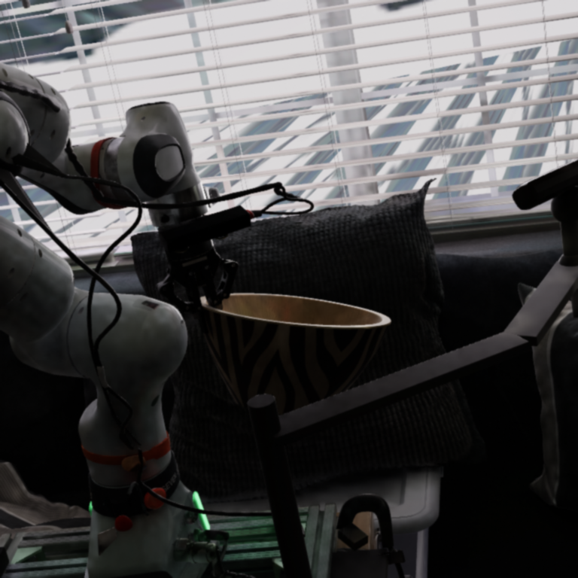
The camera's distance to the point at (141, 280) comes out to 2.20 metres.
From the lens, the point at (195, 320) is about 2.05 metres away.
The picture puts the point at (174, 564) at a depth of 1.44 metres.
